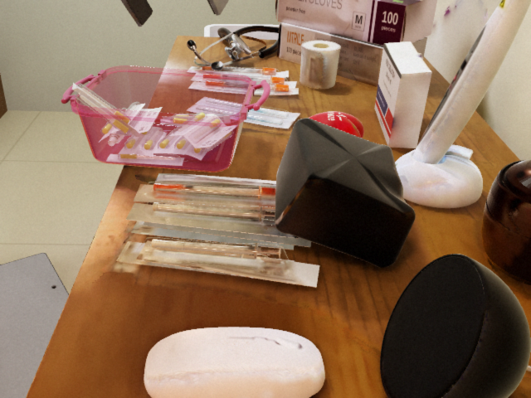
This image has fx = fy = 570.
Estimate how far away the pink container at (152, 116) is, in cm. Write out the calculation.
Real span ≈ 17.4 cm
Endpoints: (71, 110), (242, 124)
Span in the image = √((242 − 71)² + (124 − 110)²) = 172 px
Distance from the camera = focal length × real span ÷ span in the image = 570 × 17.4 ÷ 172 = 57.7 cm
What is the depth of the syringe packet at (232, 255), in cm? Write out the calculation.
Real span ≈ 14.3 cm
Endpoints: (143, 242), (319, 269)
Span in the image = √((319 − 143)² + (269 − 242)²) = 178 px
Distance from the camera = focal length × real span ÷ span in the image = 570 × 14.3 ÷ 178 = 45.8 cm
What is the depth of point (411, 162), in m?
0.582
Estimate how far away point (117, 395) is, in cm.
35.5
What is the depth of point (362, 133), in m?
0.657
